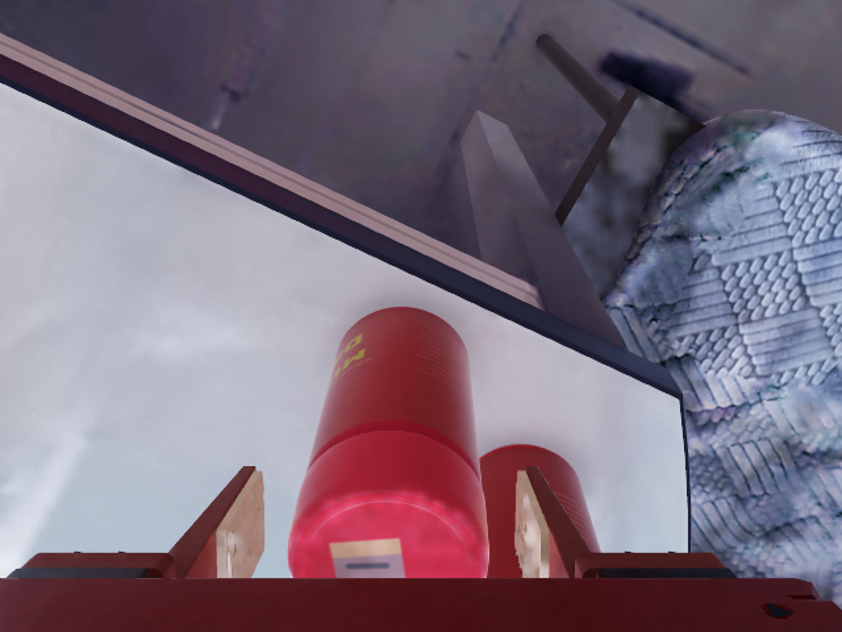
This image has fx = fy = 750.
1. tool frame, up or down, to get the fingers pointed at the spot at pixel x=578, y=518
In the gripper's frame, the vertical direction toward the spot at pixel x=578, y=518 is down.
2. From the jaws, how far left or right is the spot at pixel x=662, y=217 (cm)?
About 18.4 centimetres right.
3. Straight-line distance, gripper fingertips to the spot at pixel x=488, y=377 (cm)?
The fingertips are 8.4 centimetres from the spot at pixel x=488, y=377.
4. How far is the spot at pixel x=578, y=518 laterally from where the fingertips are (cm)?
Probably 6.0 centimetres right.
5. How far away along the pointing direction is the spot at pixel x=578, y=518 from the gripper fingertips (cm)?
I'd say 4.3 centimetres.
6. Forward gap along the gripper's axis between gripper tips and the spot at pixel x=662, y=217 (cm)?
Roughly 35.8 centimetres.
